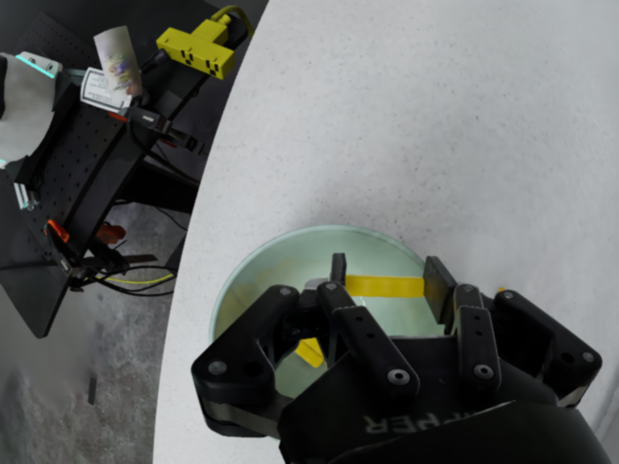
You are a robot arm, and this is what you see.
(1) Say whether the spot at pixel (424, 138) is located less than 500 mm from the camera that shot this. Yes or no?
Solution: yes
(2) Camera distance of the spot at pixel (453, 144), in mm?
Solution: 280 mm
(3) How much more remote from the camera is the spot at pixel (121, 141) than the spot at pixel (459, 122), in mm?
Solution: 94 mm
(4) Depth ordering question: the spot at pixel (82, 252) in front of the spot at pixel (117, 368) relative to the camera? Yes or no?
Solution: yes
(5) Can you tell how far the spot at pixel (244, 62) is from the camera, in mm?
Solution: 290 mm
